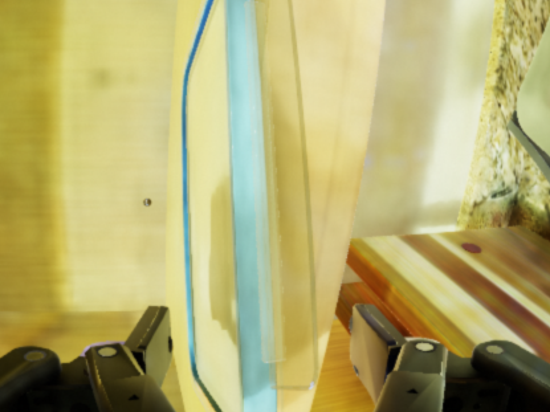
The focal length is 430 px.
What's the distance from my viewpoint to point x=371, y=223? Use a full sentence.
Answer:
Seen from the camera, point x=371, y=223 lies at a depth of 549 mm.
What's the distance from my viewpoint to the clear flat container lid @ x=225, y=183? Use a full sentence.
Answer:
Seen from the camera, the clear flat container lid @ x=225, y=183 lies at a depth of 139 mm.
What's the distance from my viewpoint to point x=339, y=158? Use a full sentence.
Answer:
Seen from the camera, point x=339, y=158 lies at a depth of 149 mm.
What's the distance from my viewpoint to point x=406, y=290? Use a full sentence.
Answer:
Seen from the camera, point x=406, y=290 lies at a depth of 373 mm.
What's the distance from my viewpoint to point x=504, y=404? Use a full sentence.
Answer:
Seen from the camera, point x=504, y=404 lies at a depth of 92 mm.
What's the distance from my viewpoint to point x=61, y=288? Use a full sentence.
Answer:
Seen from the camera, point x=61, y=288 lies at a depth of 438 mm.
